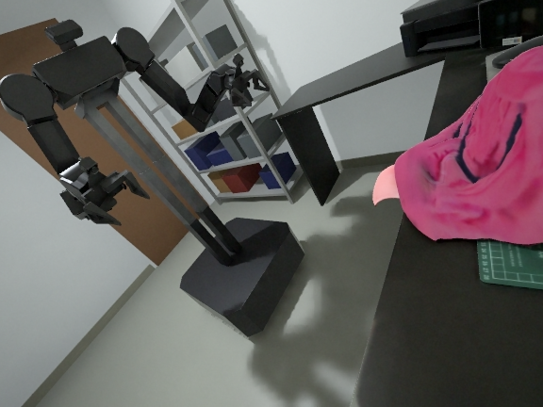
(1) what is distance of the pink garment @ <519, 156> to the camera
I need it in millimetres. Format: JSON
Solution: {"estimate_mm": 335}
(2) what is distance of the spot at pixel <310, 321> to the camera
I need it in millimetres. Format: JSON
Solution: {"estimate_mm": 1147}
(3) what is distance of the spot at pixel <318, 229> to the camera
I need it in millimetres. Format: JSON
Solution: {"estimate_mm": 1597}
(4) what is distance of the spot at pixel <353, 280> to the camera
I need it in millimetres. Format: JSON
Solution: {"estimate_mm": 1209}
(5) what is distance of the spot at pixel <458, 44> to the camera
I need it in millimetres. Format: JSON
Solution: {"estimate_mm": 795}
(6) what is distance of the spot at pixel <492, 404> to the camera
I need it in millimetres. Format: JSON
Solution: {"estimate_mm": 231}
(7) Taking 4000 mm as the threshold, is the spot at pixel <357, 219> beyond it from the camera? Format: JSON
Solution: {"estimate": false}
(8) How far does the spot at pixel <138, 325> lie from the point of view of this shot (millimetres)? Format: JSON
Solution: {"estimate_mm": 1716}
